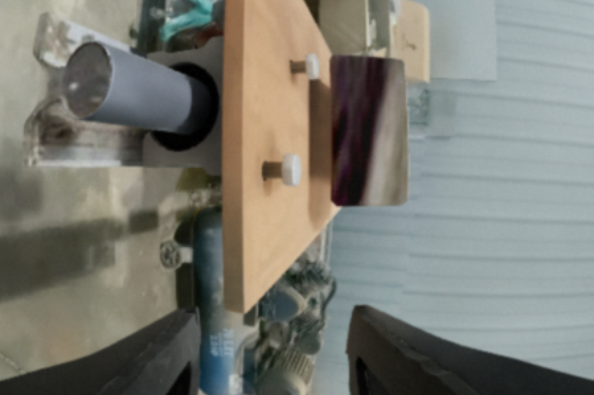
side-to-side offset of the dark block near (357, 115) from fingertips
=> Right by 4.5 cm
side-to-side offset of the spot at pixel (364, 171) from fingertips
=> Right by 4.8 cm
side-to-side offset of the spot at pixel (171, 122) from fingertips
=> Left by 3.1 cm
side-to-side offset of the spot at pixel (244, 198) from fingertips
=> Left by 0.8 cm
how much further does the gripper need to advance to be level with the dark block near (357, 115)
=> 10.6 cm
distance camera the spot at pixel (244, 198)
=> 9.8 cm
